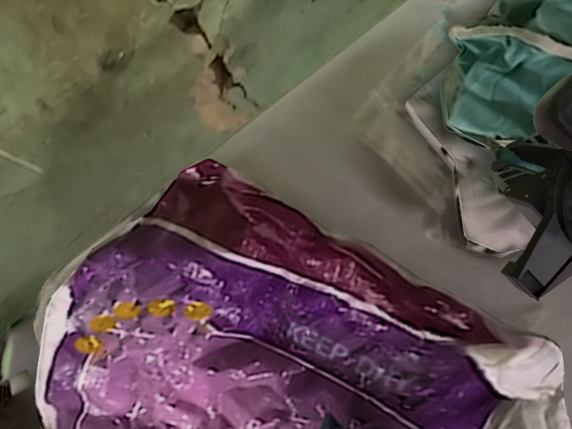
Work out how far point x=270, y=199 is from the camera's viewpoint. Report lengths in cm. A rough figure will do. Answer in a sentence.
The camera is 46 centimetres from point x=270, y=199.
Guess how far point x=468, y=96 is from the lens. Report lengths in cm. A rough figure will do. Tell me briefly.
Approximately 49 centimetres.
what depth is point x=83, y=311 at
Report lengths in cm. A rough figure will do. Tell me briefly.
Maybe 52 centimetres.
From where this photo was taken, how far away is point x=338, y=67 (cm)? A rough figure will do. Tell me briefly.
57 centimetres or so.
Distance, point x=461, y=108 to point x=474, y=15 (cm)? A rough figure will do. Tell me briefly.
Looks like 10 centimetres.
